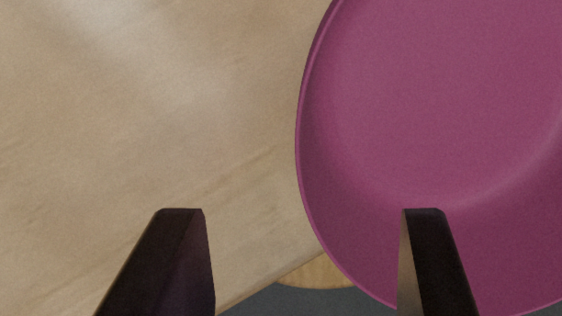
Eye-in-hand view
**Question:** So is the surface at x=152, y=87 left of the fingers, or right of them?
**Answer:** left

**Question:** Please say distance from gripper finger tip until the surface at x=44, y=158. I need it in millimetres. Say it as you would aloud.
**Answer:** one hundred nine millimetres

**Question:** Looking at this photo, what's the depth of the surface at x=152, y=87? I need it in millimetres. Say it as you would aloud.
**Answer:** one hundred sixty-five millimetres

